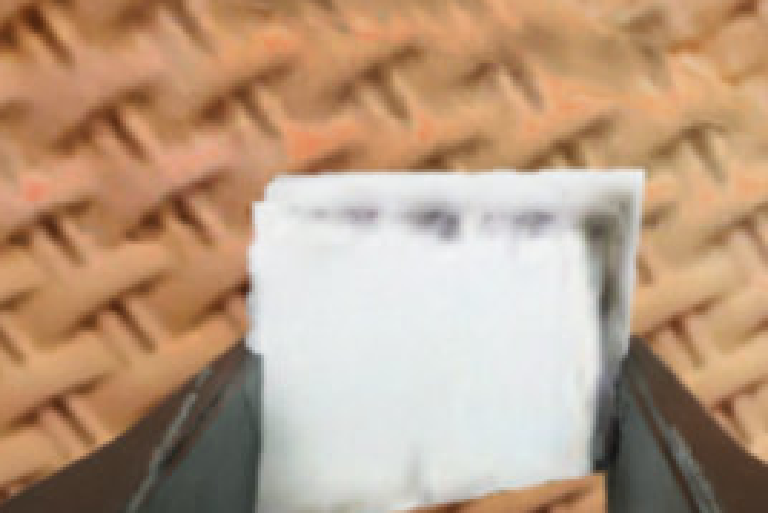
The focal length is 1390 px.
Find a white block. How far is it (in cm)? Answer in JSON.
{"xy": [414, 339], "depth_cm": 13.4}
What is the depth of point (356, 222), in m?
0.14
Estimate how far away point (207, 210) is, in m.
0.21
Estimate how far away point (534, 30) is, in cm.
20.4
